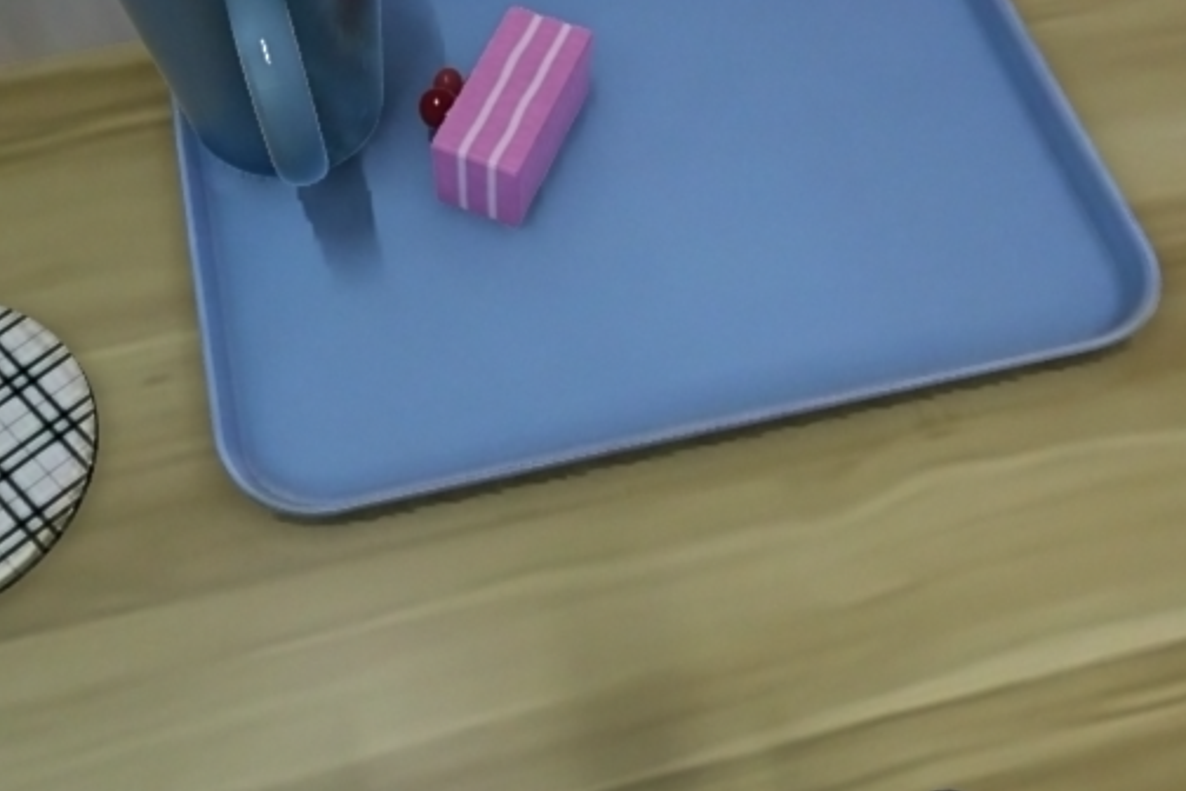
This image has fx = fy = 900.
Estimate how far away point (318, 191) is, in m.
0.304
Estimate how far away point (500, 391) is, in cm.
27.7
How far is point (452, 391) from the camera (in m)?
0.277
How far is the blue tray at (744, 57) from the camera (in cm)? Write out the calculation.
Real size ≈ 30.5 cm
Opposite edges: (193, 270), (1057, 82)
Size in the image = √((1057 - 193)² + (270 - 82)²) = 884 px
Depth = focal length × real size / size in the image = 900 × 30.5 / 884 = 31.1 cm
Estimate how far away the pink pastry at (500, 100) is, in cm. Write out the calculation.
Real size ≈ 6.9 cm
Opposite edges: (447, 204), (545, 16)
Size in the image = √((545 - 447)² + (204 - 16)²) = 212 px
Depth = focal length × real size / size in the image = 900 × 6.9 / 212 = 29.3 cm
